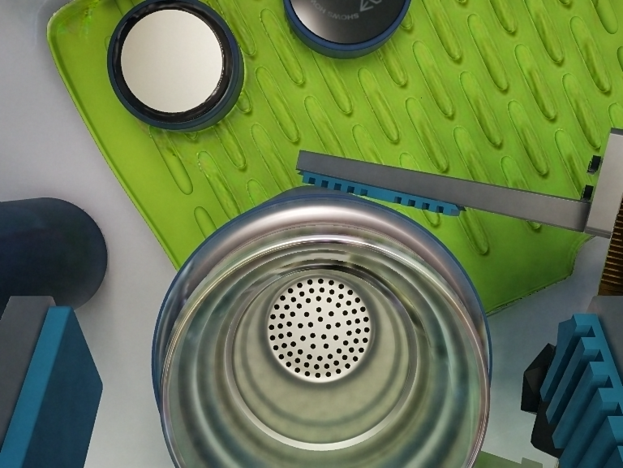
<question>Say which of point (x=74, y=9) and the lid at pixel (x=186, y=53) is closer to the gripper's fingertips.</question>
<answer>the lid at pixel (x=186, y=53)</answer>
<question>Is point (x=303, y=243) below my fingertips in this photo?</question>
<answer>no</answer>
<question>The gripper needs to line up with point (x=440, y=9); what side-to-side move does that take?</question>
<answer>right 0.06 m</answer>
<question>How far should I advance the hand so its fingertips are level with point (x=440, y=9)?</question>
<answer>0.27 m</answer>
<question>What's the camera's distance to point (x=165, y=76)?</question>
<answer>0.33 m</answer>
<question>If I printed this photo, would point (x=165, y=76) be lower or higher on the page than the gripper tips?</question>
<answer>higher</answer>
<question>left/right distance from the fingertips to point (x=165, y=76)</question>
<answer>left 0.07 m</answer>
